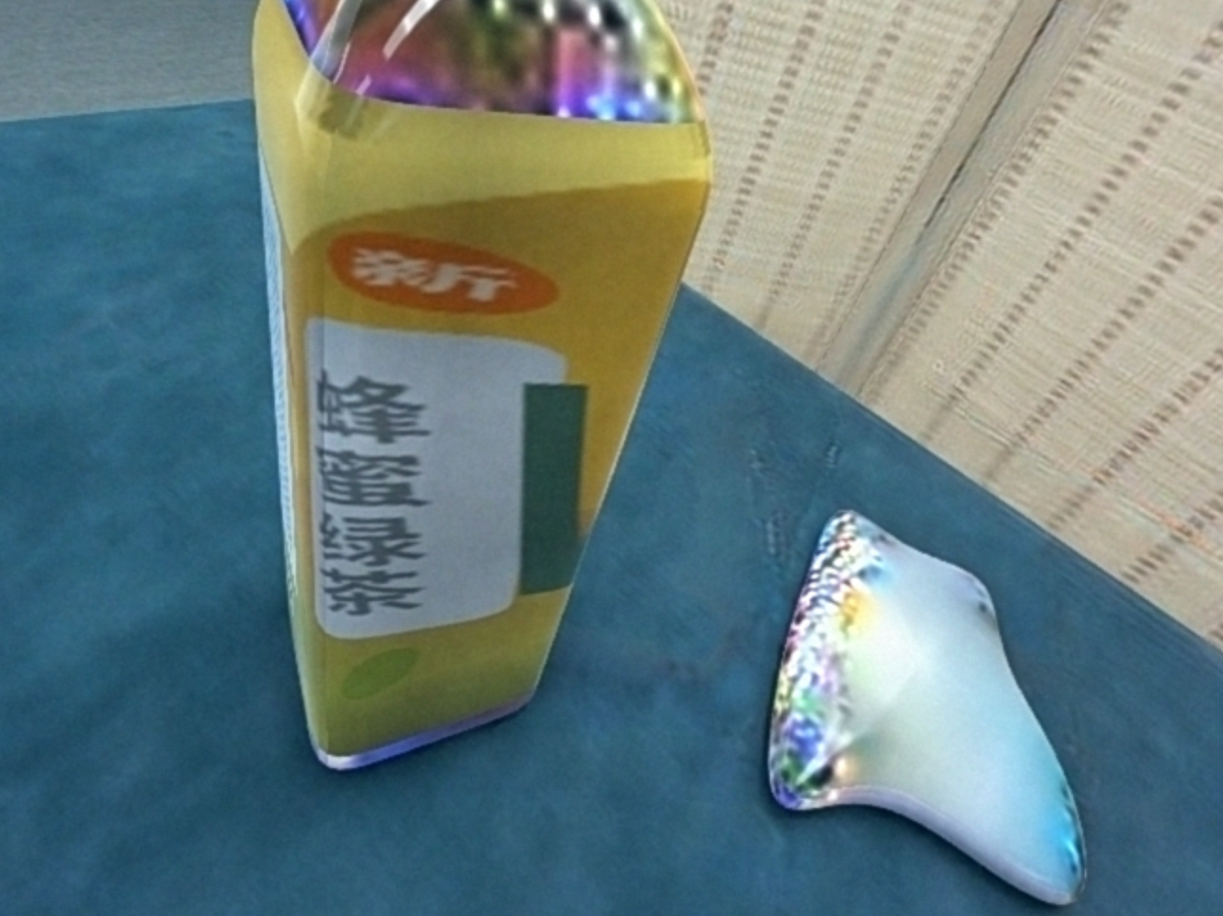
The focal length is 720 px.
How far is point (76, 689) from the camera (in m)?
0.173
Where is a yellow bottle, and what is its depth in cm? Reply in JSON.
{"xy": [486, 107], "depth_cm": 8.1}
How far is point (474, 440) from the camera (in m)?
0.112
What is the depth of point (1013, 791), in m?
0.194
